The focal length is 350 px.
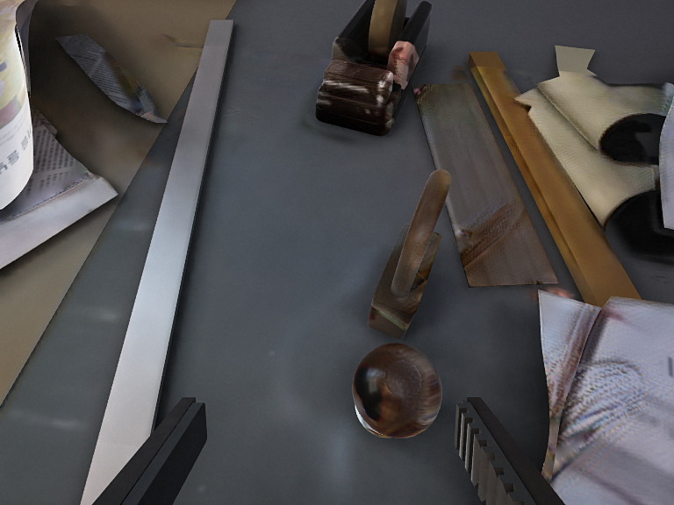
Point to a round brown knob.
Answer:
(395, 396)

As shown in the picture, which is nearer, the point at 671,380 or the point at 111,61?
the point at 671,380

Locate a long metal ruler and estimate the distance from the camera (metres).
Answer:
(146, 349), 0.188 metres

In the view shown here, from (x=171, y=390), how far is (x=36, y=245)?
136 mm

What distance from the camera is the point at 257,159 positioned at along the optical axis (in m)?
0.275

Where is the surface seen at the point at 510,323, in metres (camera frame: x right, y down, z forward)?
(0.101, 0.042, 0.203)

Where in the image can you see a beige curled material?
[574,117]

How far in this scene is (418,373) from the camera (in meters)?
0.132

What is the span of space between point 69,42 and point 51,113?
0.112 metres

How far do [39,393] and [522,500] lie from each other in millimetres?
224

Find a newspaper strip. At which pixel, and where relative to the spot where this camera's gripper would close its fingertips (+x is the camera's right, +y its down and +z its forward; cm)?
[119,90], offset (-19.1, -18.9, 21.3)

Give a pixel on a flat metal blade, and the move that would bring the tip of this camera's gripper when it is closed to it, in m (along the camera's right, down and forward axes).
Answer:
(477, 166), offset (0.110, -0.113, 0.174)

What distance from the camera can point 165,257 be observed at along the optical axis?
0.219 m

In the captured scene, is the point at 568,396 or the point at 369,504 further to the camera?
the point at 369,504

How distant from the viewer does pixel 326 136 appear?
290 mm

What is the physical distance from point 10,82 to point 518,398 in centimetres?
44.4

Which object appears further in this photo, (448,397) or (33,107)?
(33,107)

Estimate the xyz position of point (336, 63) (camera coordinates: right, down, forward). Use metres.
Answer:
(0.000, -0.150, 0.276)

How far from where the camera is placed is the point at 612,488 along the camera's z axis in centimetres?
12.1

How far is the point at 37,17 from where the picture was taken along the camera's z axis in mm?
396

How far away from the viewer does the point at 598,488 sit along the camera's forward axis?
121 millimetres

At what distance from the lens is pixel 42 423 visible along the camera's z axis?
17.3cm
